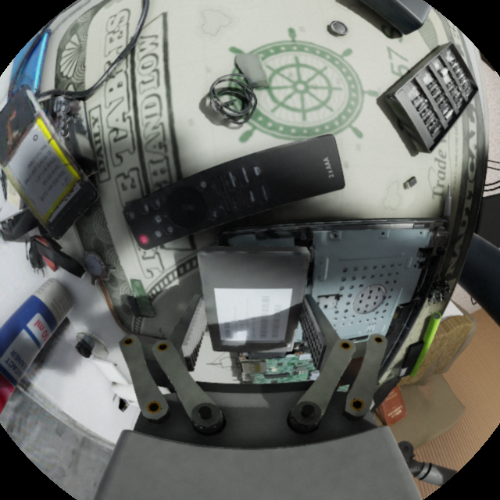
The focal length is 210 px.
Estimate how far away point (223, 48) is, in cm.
10.7
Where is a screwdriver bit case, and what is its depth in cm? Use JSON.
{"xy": [414, 91], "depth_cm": 10.6}
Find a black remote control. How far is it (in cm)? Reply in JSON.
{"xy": [301, 161], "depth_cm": 13.3}
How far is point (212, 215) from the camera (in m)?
0.15
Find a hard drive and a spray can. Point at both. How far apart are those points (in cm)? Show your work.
Hard drive: at (262, 285), depth ≈ 13.6 cm
Spray can: at (28, 333), depth ≈ 12.8 cm
Offset in the image plane ≈ 27.2 cm
Depth offset = 13.6 − 12.8 = 0.8 cm
Straight-line distance = √(offset in the image plane² + depth offset²) = √(27.2² + 0.8²) = 27.2 cm
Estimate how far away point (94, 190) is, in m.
0.15
